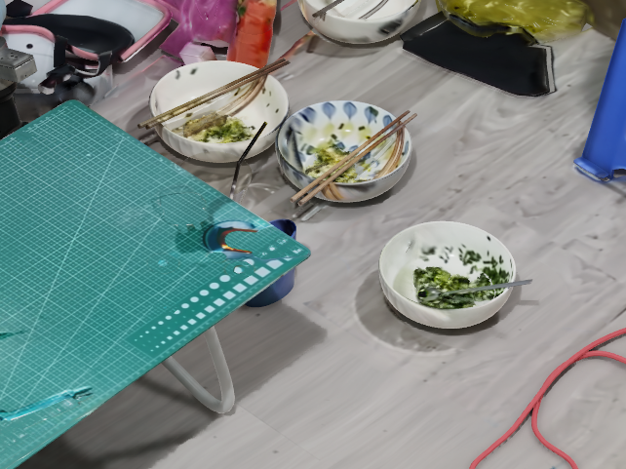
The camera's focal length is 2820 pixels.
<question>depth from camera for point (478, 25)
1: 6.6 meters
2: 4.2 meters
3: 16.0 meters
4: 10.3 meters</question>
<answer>2</answer>
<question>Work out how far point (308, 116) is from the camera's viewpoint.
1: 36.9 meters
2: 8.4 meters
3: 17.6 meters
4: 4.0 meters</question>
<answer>4</answer>
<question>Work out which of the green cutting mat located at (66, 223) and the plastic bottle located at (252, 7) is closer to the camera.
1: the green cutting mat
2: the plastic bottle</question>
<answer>1</answer>
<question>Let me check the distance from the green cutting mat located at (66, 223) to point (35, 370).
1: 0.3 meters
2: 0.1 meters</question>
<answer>1</answer>
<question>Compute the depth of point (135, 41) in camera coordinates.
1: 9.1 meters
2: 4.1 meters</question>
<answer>2</answer>
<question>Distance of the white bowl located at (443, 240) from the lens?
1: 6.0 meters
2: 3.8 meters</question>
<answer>2</answer>
